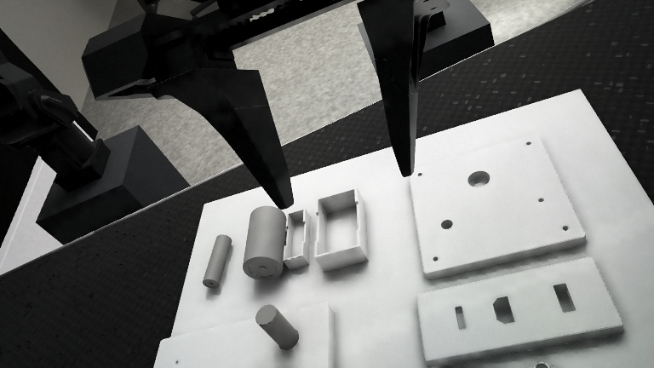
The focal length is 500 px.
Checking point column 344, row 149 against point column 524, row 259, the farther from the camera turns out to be point column 344, row 149.
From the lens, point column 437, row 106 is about 508 mm away.
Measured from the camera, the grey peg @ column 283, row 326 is 345 mm away.
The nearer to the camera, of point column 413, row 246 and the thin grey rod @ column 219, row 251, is point column 413, row 246.
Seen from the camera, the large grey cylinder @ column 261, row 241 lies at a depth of 418 mm.
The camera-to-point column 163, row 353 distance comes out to 403 mm.
